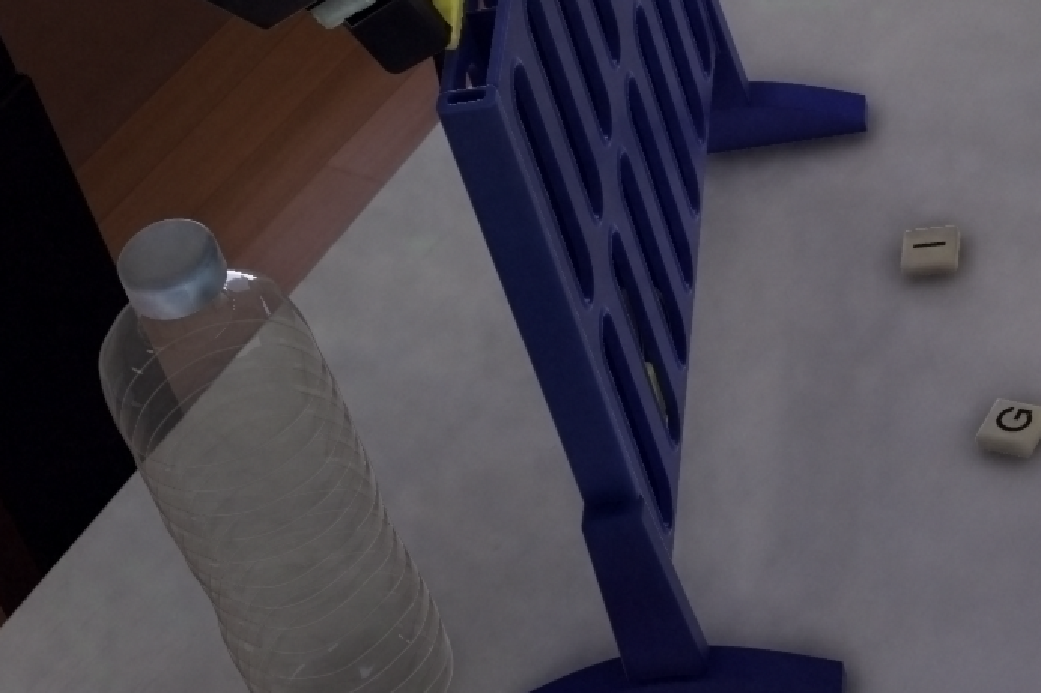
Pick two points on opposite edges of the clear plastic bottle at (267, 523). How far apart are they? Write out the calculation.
Real size ≈ 6.2 cm
Endpoints: (186, 563), (374, 472)
Size in pixels = √((374 − 186)² + (563 − 472)²) = 209 px
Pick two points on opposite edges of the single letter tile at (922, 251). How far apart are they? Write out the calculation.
Real size ≈ 2.0 cm
Endpoints: (901, 253), (959, 248)
Size in pixels = √((959 − 901)² + (253 − 248)²) = 58 px
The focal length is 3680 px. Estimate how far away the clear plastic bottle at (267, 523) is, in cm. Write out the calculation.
Depth = focal length × real size / size in pixels = 3680 × 6.2 / 209 = 109.2 cm
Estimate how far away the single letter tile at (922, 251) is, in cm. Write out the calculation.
Depth = focal length × real size / size in pixels = 3680 × 2.0 / 58 = 126.9 cm
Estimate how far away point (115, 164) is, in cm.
243.2
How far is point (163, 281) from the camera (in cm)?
102.4
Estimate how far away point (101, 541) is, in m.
1.251
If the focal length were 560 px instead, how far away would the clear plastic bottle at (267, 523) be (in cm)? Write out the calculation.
Depth = focal length × real size / size in pixels = 560 × 6.2 / 209 = 16.6 cm
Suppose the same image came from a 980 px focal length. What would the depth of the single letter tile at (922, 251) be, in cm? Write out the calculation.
Depth = focal length × real size / size in pixels = 980 × 2.0 / 58 = 33.8 cm
